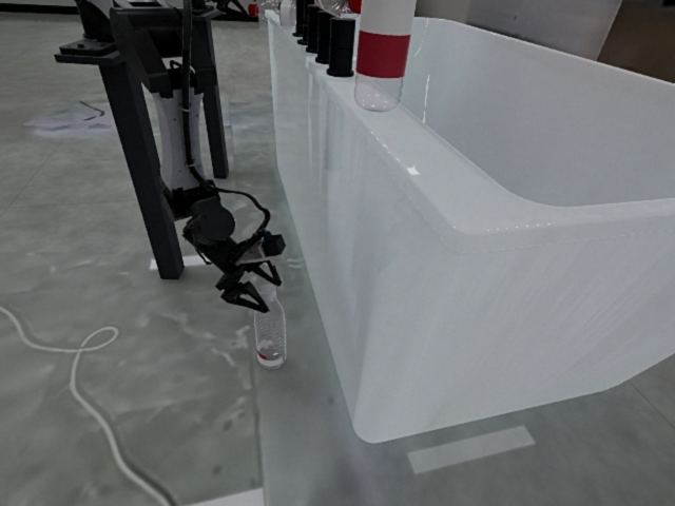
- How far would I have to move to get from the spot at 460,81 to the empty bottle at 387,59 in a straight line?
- 114.7 centimeters
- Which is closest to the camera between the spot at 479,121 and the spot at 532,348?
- the spot at 532,348
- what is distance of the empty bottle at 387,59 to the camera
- 45.8 centimeters
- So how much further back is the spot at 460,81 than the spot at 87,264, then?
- 36.1 centimeters
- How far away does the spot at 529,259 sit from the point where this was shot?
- 35.0 centimeters
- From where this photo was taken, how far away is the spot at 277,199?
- 144.2 centimeters
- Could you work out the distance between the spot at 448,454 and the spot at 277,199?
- 102.8 centimeters
